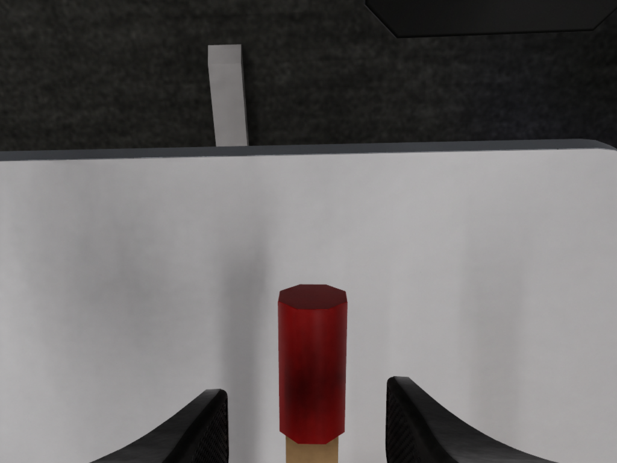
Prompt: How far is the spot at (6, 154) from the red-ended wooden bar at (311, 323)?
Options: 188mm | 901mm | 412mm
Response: 188mm

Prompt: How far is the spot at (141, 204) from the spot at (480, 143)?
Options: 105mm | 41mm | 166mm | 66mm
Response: 166mm

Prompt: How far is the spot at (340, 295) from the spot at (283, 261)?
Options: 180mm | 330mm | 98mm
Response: 98mm

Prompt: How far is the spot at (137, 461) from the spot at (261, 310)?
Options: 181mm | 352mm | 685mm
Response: 181mm

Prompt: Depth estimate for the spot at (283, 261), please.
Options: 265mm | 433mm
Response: 265mm

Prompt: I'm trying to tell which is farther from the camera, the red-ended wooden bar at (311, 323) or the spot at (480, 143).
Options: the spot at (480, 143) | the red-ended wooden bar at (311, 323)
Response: the spot at (480, 143)

